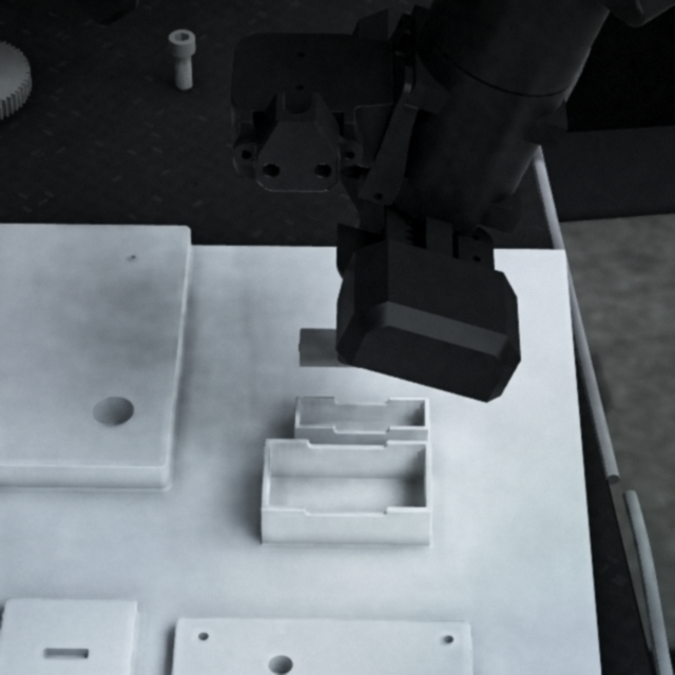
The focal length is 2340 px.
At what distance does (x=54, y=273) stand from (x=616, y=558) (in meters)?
0.275

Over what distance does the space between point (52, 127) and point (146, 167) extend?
5.6 cm

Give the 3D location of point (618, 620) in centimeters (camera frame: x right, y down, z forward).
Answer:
(10.7, 10.8, 89.4)

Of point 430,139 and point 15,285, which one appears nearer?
point 430,139

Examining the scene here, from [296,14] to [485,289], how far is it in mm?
413

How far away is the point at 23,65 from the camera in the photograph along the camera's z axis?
1.143m

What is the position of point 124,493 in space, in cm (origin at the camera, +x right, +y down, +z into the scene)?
(-8.5, 6.2, 93.5)

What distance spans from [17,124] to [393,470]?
30.1cm

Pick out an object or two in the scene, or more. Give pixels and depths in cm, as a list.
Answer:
- small bolt [182, 57]: 113.0 cm

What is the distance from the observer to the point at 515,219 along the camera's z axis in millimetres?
851

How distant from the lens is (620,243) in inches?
90.22

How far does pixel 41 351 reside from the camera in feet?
3.202

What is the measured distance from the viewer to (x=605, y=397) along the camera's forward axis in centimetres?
213.0

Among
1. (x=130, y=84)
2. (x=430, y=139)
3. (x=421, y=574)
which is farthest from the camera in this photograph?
(x=130, y=84)

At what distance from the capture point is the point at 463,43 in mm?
802

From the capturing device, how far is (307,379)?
0.984 m

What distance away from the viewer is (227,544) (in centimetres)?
91.4

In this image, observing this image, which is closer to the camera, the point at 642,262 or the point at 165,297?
the point at 165,297
